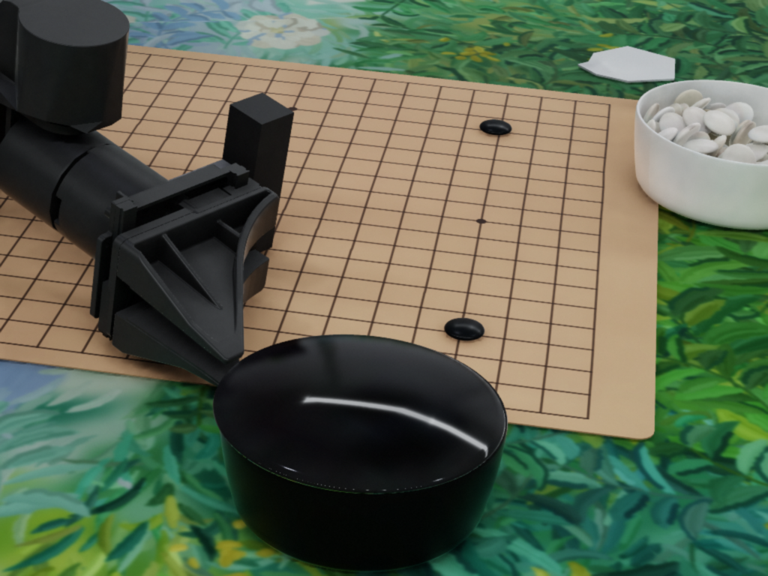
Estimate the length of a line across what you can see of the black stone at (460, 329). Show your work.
Actual size ≈ 2.2 cm
Endpoints: (444, 329), (484, 329)
Size in pixels = 484 - 444 = 40 px
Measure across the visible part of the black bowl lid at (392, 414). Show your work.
Actual size ≈ 13.0 cm
Endpoints: (213, 408), (505, 419)
Size in pixels = √((505 - 213)² + (419 - 408)²) = 292 px
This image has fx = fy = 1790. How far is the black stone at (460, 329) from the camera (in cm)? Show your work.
Depth = focal length · actual size / size in pixels = 1790 · 2.2 / 40 = 98.5 cm
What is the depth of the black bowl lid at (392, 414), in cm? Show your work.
Depth = focal length · actual size / size in pixels = 1790 · 13.0 / 292 = 79.7 cm
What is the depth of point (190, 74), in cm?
125.4
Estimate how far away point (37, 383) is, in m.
0.898
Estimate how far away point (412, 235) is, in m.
1.058
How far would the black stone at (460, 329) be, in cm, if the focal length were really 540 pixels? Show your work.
Depth = focal length · actual size / size in pixels = 540 · 2.2 / 40 = 29.7 cm
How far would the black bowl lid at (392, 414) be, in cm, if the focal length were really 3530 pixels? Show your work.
Depth = focal length · actual size / size in pixels = 3530 · 13.0 / 292 = 157.2 cm
